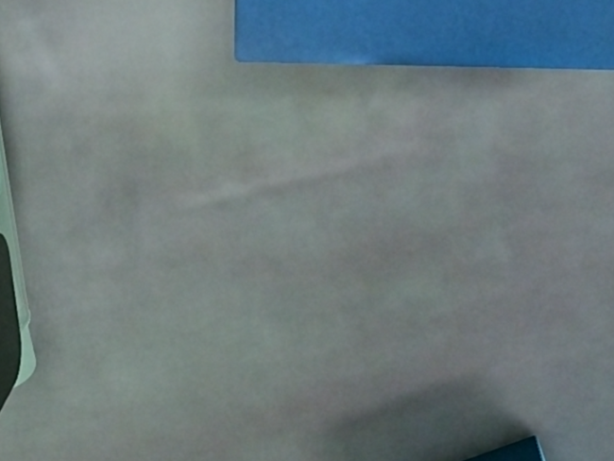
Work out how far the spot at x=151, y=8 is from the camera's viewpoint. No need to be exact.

24 cm

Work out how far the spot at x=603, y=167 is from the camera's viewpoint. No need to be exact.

26 cm

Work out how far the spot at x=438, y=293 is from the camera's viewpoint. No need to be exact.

27 cm

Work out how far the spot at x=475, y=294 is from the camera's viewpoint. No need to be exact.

27 cm

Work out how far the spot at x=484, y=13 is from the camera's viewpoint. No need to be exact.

17 cm

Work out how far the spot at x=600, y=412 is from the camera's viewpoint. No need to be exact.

29 cm

